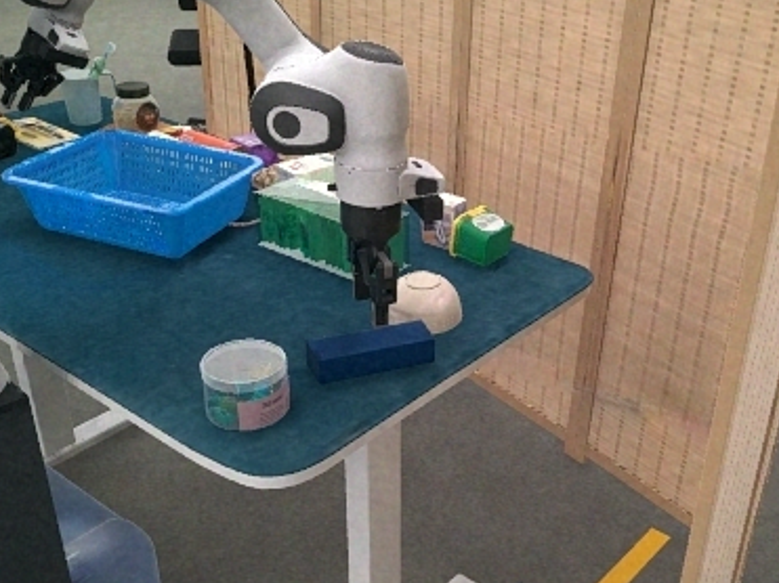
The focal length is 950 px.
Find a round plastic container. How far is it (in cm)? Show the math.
Location: (225, 407)
Endpoints: (206, 409), (289, 396)
Apparent size = sqrt((289 - 206)^2 + (409 - 396)^2) = 84 px
Real size: about 9.8 cm
Distance = focal length * real size / apparent size = 950 * 9.8 / 84 = 110.8 cm
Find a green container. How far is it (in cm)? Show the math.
Location: (483, 229)
Endpoints: (453, 225), (510, 245)
Apparent size = sqrt((510 - 453)^2 + (245 - 225)^2) = 60 px
Real size: about 10.3 cm
Distance = focal length * real size / apparent size = 950 * 10.3 / 60 = 163.1 cm
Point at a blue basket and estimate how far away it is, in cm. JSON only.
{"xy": [181, 231], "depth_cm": 148.3}
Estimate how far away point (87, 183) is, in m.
1.765
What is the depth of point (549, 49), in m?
2.062
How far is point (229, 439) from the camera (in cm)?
111.6
